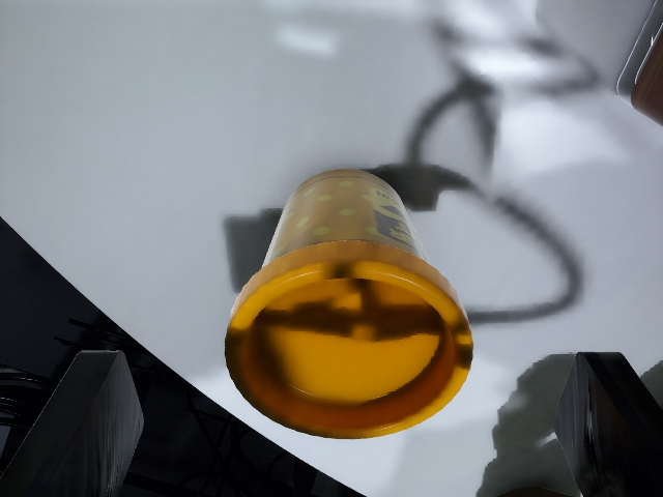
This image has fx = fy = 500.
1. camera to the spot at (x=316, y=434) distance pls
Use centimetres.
11.5 centimetres
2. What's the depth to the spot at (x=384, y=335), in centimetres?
10.8 centimetres
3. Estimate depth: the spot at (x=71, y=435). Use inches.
2.9 inches
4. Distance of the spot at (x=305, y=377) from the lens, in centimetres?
11.6 centimetres
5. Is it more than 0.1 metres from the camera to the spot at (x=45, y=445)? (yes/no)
No
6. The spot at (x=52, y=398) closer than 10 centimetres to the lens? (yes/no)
Yes
